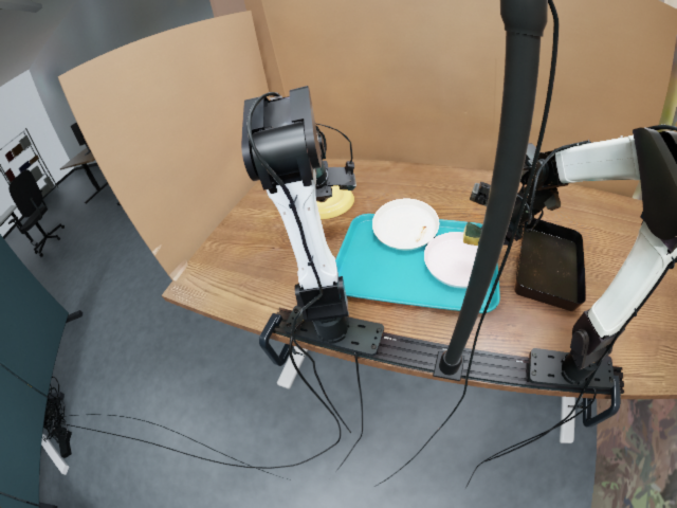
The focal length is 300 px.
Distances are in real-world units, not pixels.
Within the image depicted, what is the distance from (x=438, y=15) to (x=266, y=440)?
1714 millimetres

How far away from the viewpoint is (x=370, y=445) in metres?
1.051

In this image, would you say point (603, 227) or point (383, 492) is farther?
point (383, 492)

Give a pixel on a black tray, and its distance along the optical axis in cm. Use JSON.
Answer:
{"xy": [556, 286], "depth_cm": 60.1}

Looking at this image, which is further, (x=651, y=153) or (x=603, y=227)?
(x=603, y=227)

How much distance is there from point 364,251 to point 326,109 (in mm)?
659

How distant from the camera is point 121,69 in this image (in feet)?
1.721

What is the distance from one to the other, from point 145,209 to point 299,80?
76.5cm

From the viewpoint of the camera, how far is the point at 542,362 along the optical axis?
453mm

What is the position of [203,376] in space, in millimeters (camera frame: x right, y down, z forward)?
(-700, 634, 1375)

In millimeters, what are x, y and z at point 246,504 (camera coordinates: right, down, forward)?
(-376, 1028, 903)

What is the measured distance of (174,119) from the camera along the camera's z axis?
0.736 m

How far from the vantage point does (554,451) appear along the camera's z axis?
0.834 meters

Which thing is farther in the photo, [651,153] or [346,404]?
[346,404]

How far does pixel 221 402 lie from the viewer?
1262 mm

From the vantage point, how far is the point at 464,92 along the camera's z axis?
2.766 feet

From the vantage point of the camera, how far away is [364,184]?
1038mm

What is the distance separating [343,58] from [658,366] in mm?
1320
